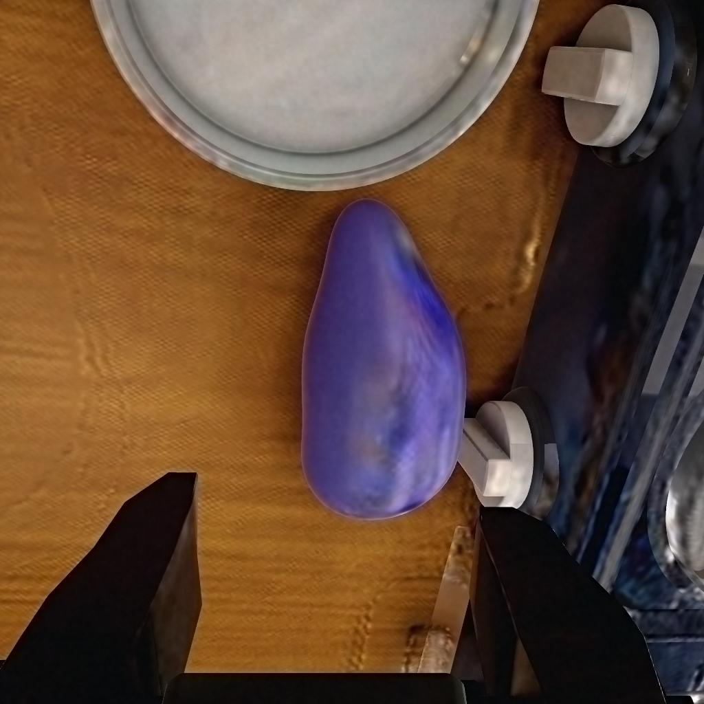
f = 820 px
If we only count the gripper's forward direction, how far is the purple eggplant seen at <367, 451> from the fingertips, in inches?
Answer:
1.2 inches
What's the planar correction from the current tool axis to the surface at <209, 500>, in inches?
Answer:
1.4 inches to the left, 1.5 inches down
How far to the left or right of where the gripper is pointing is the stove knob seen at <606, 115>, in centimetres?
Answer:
5.4 centimetres to the right
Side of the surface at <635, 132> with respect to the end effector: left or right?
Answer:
Right
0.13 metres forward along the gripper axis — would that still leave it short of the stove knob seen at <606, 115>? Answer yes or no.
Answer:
No
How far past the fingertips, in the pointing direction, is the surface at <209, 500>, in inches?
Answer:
2.5 inches
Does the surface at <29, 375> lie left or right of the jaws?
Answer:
Left
